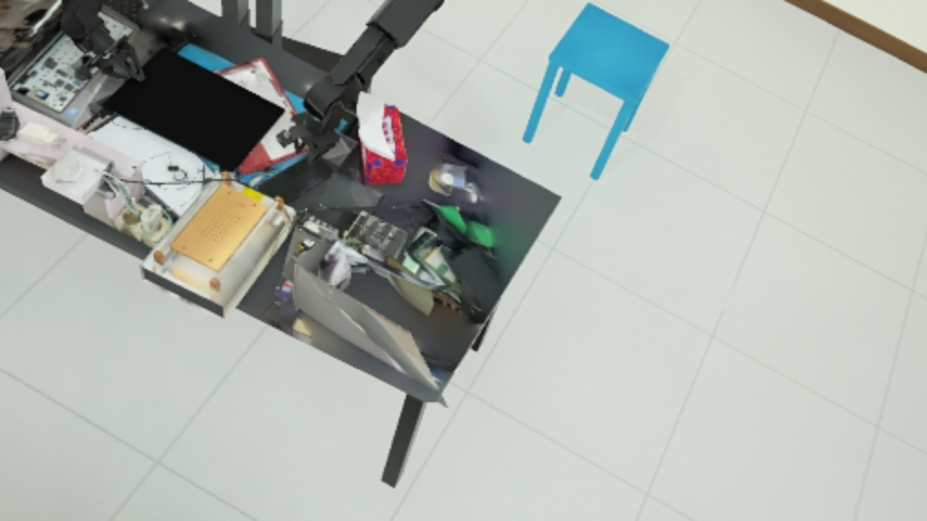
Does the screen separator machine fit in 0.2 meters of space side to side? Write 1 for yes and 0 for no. 0
